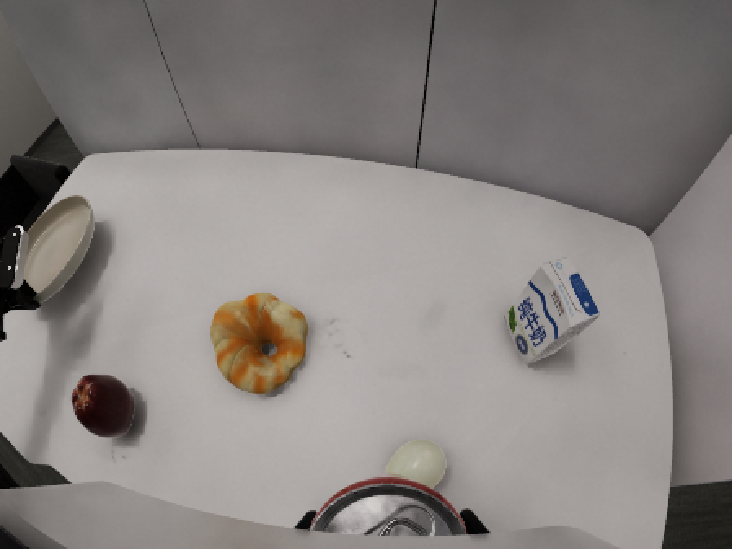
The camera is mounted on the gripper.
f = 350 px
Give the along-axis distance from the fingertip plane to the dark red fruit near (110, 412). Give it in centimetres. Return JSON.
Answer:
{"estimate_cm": 13.9}
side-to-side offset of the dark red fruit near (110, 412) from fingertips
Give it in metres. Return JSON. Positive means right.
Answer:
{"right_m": -0.293}
